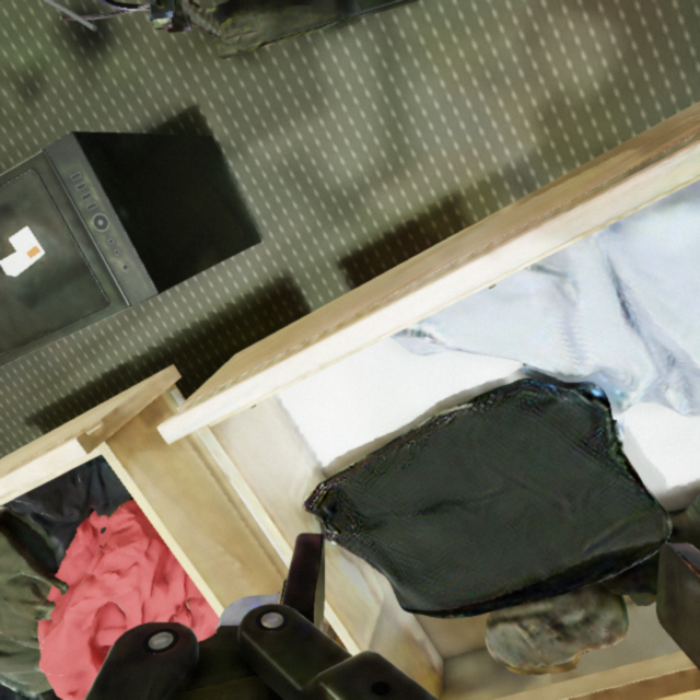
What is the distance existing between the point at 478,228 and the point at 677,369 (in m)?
0.226

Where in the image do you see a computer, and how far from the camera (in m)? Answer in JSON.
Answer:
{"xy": [151, 191], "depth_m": 0.865}

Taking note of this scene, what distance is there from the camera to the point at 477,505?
617mm

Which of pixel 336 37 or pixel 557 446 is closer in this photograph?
pixel 557 446

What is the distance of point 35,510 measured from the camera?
69.6 centimetres

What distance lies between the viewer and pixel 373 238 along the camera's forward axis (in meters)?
1.176

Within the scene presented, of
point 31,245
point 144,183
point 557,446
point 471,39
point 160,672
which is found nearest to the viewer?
point 160,672

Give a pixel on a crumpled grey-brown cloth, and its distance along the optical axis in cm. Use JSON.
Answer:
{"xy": [586, 626], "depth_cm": 59.7}

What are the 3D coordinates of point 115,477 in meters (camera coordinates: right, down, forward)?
(-0.303, 0.165, 0.749)

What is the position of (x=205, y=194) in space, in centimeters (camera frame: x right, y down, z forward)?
(-25.7, -27.7, 103.1)

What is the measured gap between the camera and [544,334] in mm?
557

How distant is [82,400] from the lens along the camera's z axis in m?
1.432

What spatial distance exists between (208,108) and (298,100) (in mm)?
184

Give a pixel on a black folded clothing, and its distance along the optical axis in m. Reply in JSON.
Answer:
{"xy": [578, 504], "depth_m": 0.600}

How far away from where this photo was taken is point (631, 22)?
979mm

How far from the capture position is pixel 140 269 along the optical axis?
2.571 ft

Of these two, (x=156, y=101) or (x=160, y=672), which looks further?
(x=156, y=101)

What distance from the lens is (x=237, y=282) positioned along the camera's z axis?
1258mm

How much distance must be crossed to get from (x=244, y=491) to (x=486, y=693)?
0.409 meters

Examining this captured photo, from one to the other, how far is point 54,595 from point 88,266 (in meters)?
0.420
